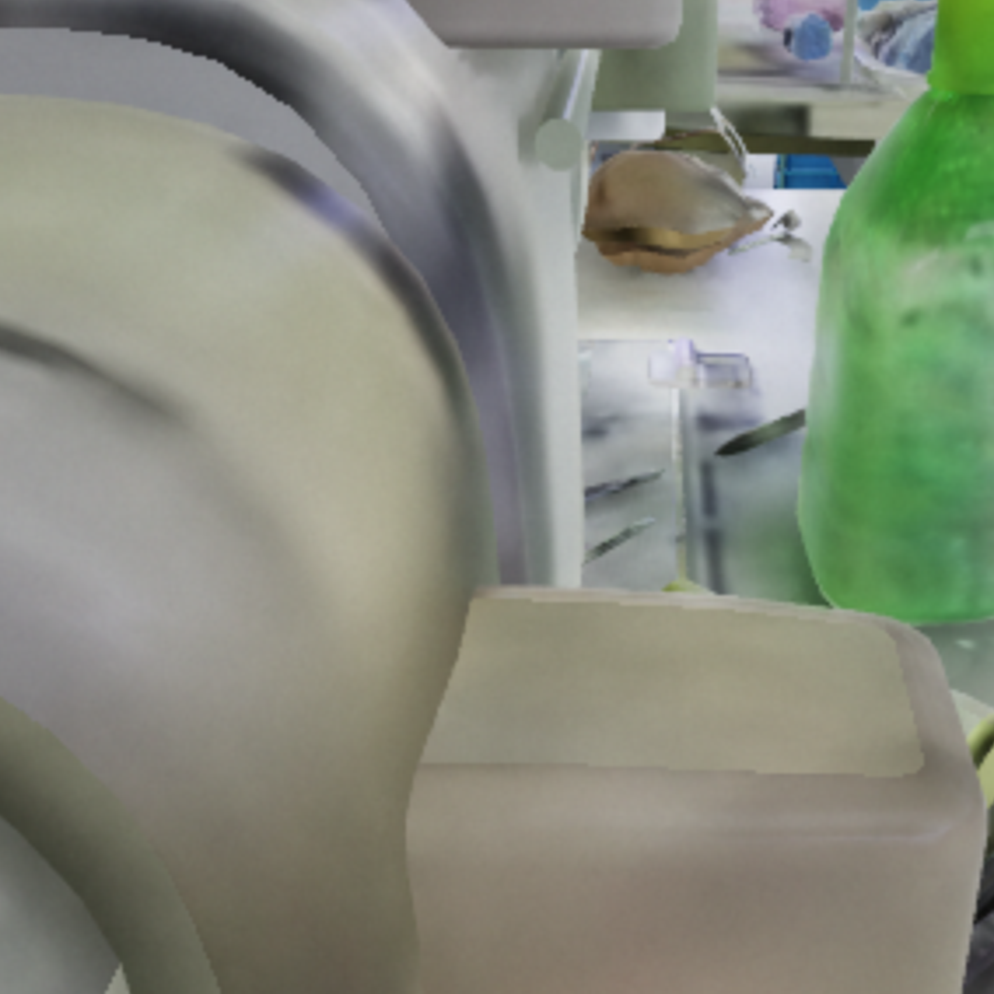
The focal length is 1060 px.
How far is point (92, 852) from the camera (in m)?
0.07
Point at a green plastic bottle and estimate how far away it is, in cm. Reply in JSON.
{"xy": [929, 390], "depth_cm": 32.9}
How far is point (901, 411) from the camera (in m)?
0.34
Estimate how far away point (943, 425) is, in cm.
33.7
